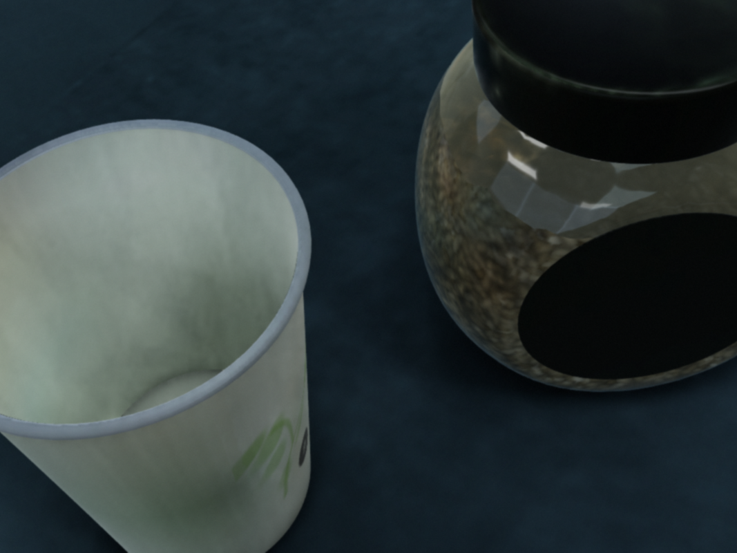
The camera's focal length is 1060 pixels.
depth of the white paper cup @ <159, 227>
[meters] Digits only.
0.236

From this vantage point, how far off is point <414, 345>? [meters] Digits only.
0.278

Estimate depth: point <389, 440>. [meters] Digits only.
0.261

